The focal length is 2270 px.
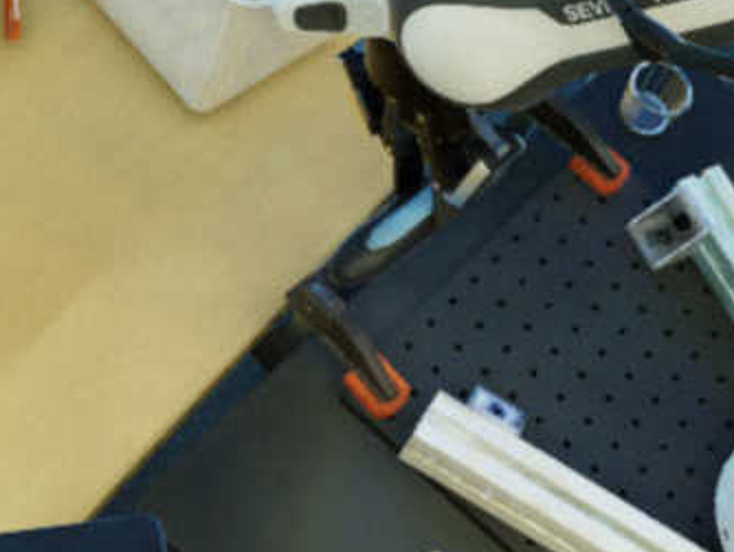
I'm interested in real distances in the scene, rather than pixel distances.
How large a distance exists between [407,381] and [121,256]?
8.54 inches

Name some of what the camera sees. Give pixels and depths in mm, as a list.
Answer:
- small glass (671,95): 1730 mm

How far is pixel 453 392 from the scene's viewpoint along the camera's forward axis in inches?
61.87

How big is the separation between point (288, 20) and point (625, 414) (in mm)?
452

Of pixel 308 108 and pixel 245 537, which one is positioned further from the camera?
pixel 308 108

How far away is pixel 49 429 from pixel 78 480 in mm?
40

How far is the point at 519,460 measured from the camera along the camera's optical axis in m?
1.51

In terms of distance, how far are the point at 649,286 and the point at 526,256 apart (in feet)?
0.31

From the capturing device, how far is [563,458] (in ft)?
5.15

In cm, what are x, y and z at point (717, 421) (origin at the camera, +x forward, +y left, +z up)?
(161.5, -25.0, -10.4)

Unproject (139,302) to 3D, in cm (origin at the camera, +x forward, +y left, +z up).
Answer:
(157.5, 15.6, -1.8)

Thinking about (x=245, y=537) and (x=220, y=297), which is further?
(x=220, y=297)

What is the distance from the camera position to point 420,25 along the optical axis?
44.67 inches

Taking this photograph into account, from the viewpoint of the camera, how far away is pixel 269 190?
64.77 inches

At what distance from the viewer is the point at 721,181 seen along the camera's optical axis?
5.475 feet

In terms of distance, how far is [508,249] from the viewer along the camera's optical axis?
5.373ft

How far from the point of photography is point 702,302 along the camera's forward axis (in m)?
1.66
